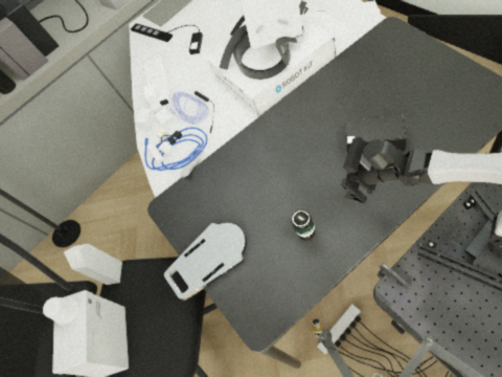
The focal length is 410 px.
Length of the straight line joining the green bottle at pixel (305, 224) and the light grey plate at pixel (207, 261)? Report lengths in cm. Leave out the unit. 36
Estimate the actual length of the light grey plate. Report lengths in cm. Leave out the unit. 28
